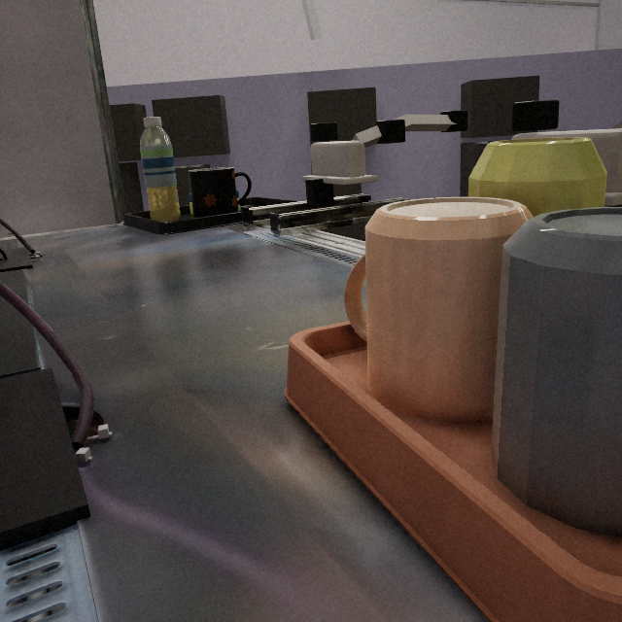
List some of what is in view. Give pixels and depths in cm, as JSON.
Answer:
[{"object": "black mug", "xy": [218, 182], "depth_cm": 104.0}]

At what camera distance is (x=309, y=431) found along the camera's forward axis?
297 millimetres

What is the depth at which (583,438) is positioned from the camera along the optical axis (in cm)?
17.5

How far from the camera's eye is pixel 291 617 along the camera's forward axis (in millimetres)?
182

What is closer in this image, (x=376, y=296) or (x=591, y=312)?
(x=591, y=312)

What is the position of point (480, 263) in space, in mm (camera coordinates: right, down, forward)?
(68, -19, 232)

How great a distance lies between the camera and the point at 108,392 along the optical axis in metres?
0.361

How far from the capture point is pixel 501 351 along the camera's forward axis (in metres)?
0.202

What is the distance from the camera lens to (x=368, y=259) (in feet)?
0.861

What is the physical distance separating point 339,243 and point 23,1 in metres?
0.743

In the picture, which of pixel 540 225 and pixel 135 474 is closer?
pixel 540 225

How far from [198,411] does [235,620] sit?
15.4 centimetres

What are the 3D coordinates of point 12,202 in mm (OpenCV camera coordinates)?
(-562, -204, 1090)

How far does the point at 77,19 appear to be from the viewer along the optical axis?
3.512ft

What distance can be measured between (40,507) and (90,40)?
3.591 ft

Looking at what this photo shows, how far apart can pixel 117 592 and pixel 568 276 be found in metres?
0.178

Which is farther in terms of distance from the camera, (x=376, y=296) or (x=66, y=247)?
(x=66, y=247)

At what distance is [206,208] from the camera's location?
1051 millimetres
